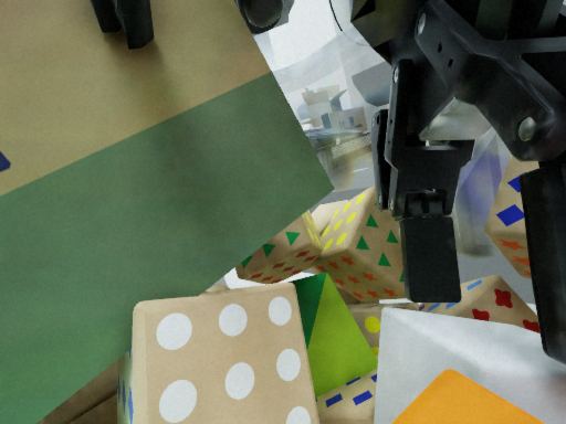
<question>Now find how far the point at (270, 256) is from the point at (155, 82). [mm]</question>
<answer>About 121 millimetres.</answer>
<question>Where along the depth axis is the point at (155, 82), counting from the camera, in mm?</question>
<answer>About 80 millimetres.</answer>
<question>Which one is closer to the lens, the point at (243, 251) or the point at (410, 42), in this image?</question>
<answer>The point at (243, 251).</answer>
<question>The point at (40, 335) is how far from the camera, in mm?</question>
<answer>About 68 millimetres.</answer>
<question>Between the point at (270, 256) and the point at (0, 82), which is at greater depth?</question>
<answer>The point at (270, 256).</answer>
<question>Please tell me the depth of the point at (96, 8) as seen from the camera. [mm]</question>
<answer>About 66 millimetres.</answer>
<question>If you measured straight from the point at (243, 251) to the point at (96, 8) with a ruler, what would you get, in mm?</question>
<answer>About 74 millimetres.</answer>
